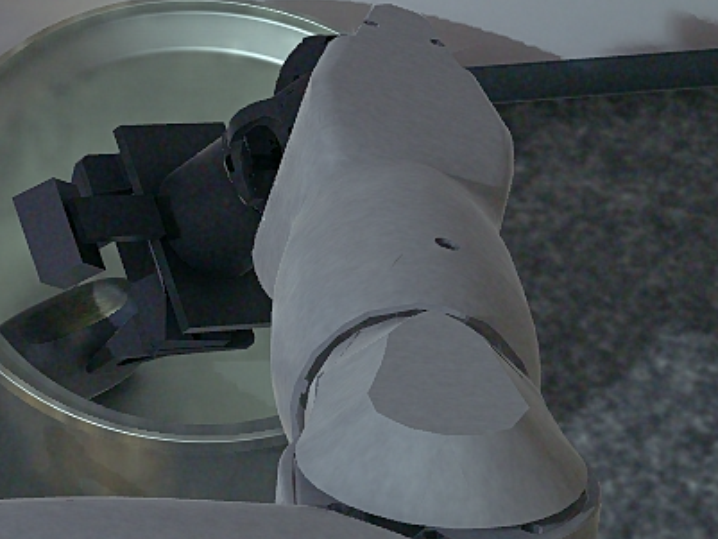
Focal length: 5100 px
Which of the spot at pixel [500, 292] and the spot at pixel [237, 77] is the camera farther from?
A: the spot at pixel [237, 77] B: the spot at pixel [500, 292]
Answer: A
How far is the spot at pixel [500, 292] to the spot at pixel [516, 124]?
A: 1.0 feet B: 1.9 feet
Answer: B
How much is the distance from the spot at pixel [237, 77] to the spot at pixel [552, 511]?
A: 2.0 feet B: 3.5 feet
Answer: A
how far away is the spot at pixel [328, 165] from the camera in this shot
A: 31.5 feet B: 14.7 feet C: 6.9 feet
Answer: C
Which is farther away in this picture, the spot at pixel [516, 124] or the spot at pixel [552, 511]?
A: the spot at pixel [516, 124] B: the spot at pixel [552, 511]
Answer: A
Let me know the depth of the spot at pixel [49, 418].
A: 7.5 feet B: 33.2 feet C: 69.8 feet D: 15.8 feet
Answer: A
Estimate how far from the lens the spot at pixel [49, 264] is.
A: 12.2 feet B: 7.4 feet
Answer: B
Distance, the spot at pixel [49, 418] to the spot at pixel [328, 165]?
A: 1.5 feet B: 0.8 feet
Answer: B
